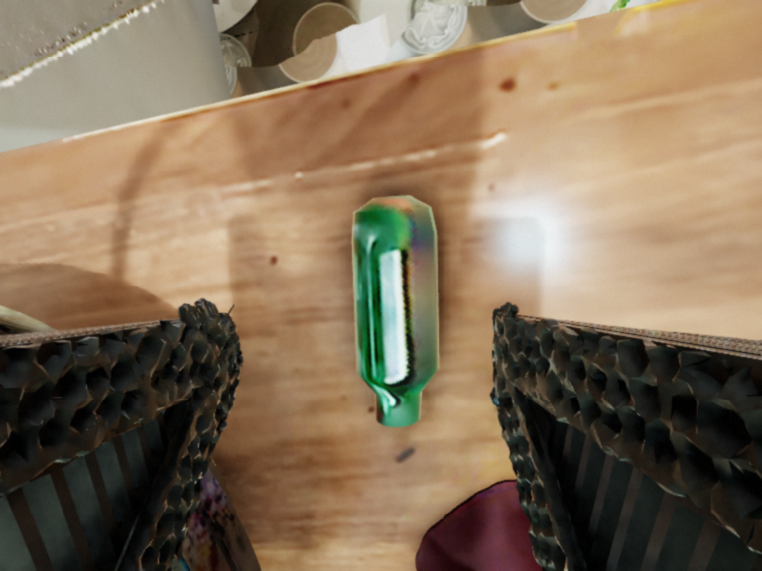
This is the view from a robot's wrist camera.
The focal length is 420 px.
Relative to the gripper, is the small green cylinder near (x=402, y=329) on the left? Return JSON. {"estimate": false}
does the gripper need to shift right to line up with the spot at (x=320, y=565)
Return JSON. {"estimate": false}
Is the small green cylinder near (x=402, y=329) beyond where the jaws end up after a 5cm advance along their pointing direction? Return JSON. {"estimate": false}
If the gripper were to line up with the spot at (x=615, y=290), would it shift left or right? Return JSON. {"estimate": "right"}
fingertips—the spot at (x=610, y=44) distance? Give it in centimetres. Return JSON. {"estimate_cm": 11.4}
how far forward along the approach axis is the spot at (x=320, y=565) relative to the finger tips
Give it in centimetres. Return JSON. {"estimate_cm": 3.9}
